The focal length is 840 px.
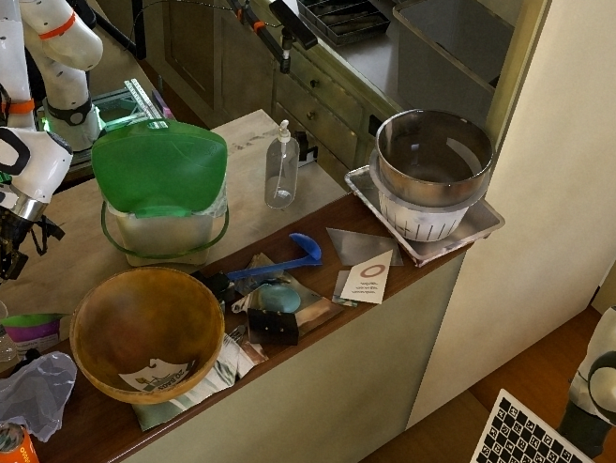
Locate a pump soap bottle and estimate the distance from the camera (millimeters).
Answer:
(284, 174), 2067 millimeters

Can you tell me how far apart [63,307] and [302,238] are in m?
0.574

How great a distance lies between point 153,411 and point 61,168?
545mm

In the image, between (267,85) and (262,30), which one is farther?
(267,85)

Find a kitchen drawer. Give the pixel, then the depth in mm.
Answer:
(328,86), 2733 mm

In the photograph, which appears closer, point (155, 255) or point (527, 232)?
point (155, 255)

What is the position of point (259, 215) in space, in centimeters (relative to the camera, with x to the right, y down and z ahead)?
(-12.4, -4.1, 214.4)

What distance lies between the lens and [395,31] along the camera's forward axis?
2.746 m

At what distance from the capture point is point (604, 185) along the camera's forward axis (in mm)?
2401

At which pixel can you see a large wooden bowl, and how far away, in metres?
(125, 336), 1.650 metres

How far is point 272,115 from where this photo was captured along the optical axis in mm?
3145

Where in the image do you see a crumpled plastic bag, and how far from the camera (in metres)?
[35, 386], 1.508 metres

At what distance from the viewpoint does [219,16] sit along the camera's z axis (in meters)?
3.143

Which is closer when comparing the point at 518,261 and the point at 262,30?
the point at 262,30

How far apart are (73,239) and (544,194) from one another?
3.898 feet

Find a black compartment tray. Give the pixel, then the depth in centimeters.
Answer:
(332, 16), 271.8 centimeters

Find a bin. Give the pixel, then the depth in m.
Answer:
(161, 190), 1.742 m

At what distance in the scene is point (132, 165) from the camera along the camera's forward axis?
1705 millimetres

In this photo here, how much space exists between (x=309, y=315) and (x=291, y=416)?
1.492 feet

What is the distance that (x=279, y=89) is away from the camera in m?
3.001

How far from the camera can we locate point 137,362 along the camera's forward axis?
163.5cm

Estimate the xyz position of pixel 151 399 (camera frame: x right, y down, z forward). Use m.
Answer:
(-0.274, 0.294, 1.471)

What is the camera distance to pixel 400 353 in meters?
2.282
